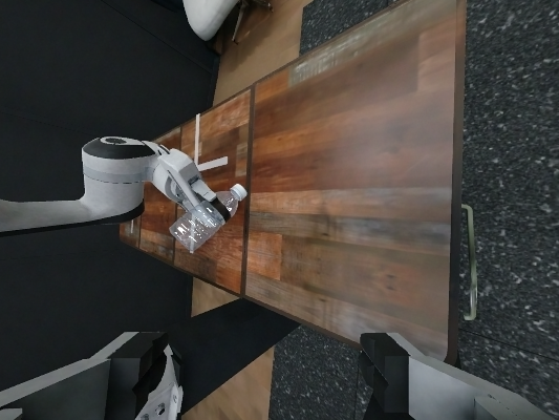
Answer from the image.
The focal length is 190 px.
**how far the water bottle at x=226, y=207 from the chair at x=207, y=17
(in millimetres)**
~1643mm

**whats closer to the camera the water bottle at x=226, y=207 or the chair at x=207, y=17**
the water bottle

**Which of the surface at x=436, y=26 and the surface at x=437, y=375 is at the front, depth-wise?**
the surface at x=437, y=375

